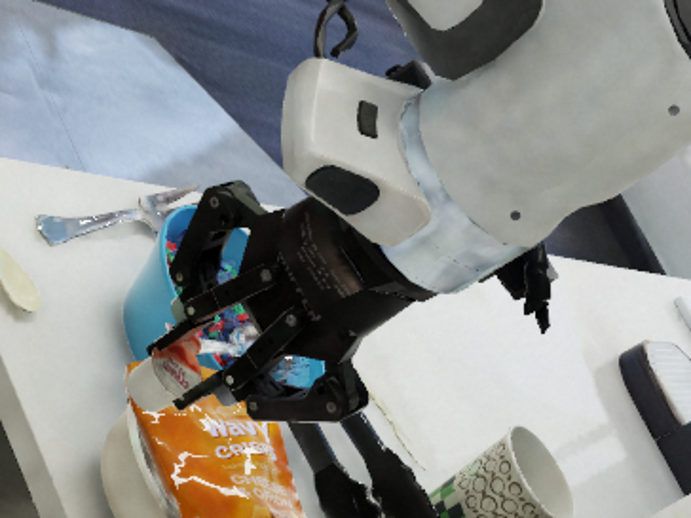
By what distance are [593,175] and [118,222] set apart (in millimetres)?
590

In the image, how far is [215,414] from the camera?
108.5 centimetres

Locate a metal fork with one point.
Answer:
(56, 224)

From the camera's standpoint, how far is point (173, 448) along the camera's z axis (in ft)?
3.41

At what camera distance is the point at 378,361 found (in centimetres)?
153.2

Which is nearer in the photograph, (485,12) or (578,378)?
(485,12)

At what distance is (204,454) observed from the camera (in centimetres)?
105.3

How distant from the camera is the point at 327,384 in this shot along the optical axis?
33.49 inches

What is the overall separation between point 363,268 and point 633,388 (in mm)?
1310

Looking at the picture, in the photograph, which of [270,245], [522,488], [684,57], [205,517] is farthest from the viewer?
[522,488]

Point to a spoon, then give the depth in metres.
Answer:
(19,296), 1.118 metres

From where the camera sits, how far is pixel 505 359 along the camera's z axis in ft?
5.88

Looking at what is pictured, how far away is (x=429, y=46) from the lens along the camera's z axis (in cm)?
74.9

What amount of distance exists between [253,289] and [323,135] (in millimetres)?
130

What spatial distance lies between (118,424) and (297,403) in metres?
0.25

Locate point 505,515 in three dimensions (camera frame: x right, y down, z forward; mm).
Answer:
(125, 200, 1358)

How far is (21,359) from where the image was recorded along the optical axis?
108.5cm

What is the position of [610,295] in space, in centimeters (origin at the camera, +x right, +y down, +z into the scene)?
(33.8, 4.6, 222.8)

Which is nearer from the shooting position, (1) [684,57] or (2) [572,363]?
(1) [684,57]
